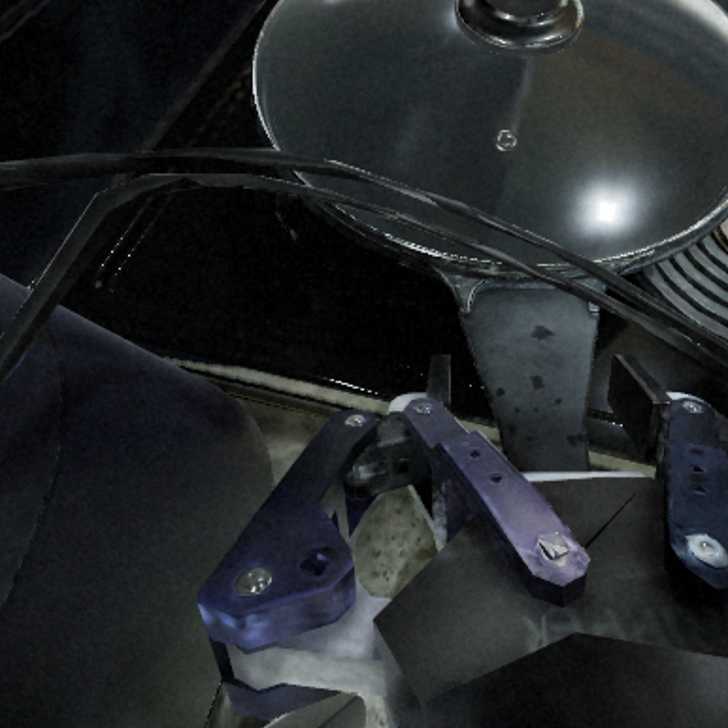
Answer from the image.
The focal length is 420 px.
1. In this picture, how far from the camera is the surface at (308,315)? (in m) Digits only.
0.248
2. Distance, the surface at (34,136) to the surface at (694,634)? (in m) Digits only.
0.319
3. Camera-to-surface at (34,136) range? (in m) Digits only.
0.245
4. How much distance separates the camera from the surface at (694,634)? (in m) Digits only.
0.057
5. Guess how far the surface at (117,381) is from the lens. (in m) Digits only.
0.158
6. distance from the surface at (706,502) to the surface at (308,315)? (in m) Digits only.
0.208
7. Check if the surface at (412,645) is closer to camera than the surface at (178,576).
yes
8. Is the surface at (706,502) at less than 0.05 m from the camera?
no
